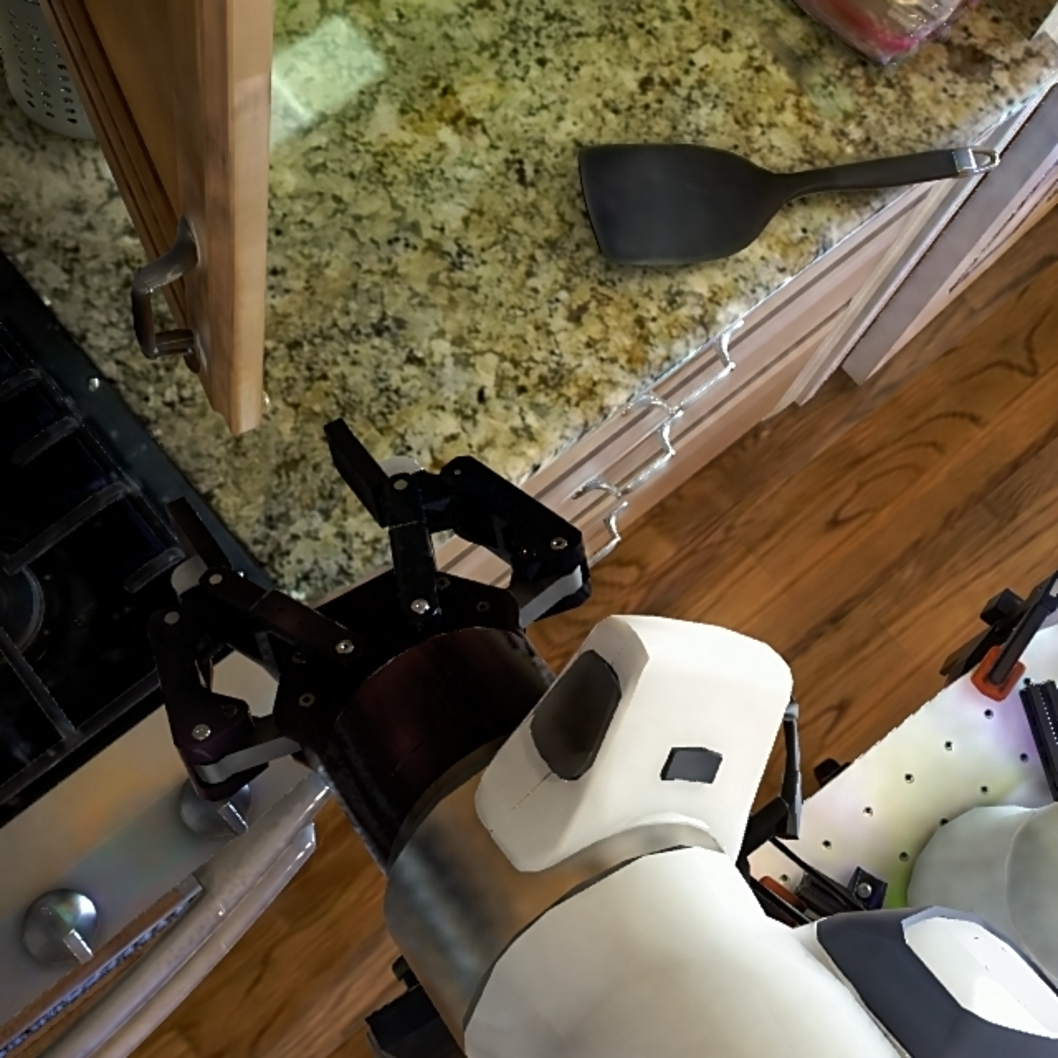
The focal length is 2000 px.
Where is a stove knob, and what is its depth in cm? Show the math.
Location: (53, 915)
Edges: (21, 925), (97, 925)
Span in the image = 97 - 21 = 76 px
Physical span ≈ 4.7 cm
Distance from the camera = focal length · physical span / span in the image = 2000 · 4.7 / 76 = 123.7 cm
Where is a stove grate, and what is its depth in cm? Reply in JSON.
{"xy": [75, 518], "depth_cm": 133.1}
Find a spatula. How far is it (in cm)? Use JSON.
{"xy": [625, 214], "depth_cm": 145.4}
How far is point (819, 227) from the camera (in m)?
1.50
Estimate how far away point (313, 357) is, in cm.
141.6
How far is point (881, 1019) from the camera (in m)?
0.50
